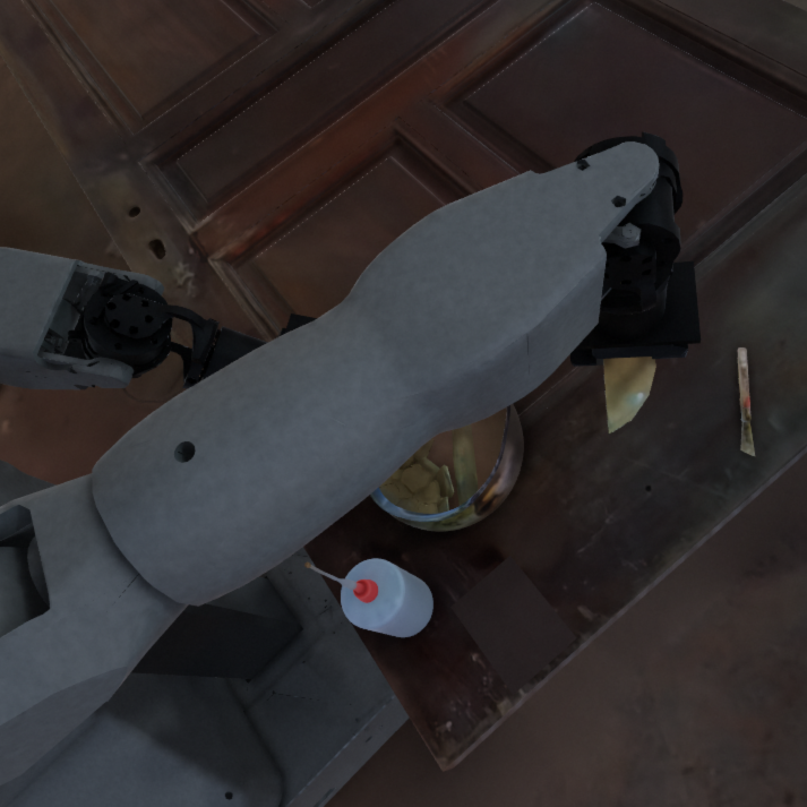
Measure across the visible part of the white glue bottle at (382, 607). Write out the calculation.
True size ≈ 5.1 cm
Edges: (371, 630), (402, 569)
Size in pixels = sqrt((402 - 371)^2 + (630 - 569)^2) = 68 px
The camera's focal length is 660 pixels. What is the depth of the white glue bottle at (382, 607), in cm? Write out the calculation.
Distance from the camera = focal length * true size / size in pixels = 660 * 5.1 / 68 = 49.5 cm
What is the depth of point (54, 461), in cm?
168.8
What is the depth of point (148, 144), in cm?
97.8
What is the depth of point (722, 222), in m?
0.705
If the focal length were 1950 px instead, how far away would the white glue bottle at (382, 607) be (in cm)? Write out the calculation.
Distance from the camera = focal length * true size / size in pixels = 1950 * 5.1 / 68 = 146.2 cm
